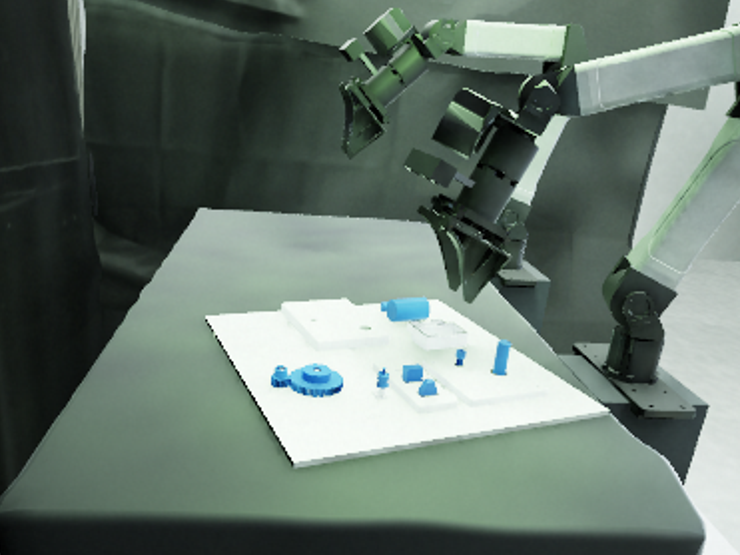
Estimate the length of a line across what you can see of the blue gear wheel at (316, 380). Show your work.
True size ≈ 6.1 cm
Edges: (289, 380), (343, 380)
Size in pixels = 343 - 289 = 54 px
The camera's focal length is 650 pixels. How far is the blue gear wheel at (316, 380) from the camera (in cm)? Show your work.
Distance from the camera = focal length · true size / size in pixels = 650 · 6.1 / 54 = 73.4 cm
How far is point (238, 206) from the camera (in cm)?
219.4
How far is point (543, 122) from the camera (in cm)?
74.3
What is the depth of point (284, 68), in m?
2.025
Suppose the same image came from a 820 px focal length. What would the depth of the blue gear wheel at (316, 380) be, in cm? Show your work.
Distance from the camera = focal length · true size / size in pixels = 820 · 6.1 / 54 = 92.6 cm
